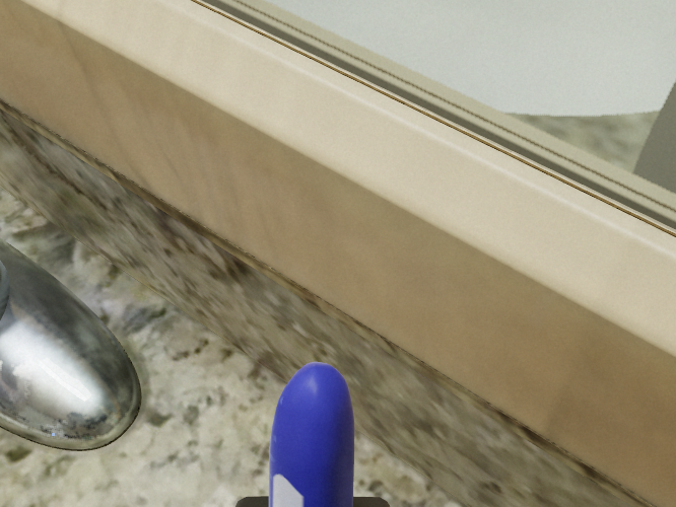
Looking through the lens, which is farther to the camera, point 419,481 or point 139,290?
point 139,290

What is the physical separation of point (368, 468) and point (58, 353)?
11.0cm

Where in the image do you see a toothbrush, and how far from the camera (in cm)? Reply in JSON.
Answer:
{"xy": [308, 403], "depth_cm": 7.0}

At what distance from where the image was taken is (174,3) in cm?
15.2

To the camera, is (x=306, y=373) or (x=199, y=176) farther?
(x=199, y=176)

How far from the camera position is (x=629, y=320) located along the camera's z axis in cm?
11.8

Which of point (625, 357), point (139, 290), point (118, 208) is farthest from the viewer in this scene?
point (139, 290)

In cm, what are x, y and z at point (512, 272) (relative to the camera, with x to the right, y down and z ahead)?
(2.9, 0.3, 12.7)

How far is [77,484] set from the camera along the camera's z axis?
9.70 inches

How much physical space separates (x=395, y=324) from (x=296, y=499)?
0.322 ft

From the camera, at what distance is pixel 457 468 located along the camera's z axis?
216 millimetres

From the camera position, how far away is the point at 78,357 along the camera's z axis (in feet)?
0.835

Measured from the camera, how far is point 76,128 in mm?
209

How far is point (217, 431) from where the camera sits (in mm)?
254

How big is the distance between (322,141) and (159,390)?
6.03 inches

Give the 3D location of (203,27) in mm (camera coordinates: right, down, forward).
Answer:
(-26, -44, 148)

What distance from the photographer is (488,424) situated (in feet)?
0.589
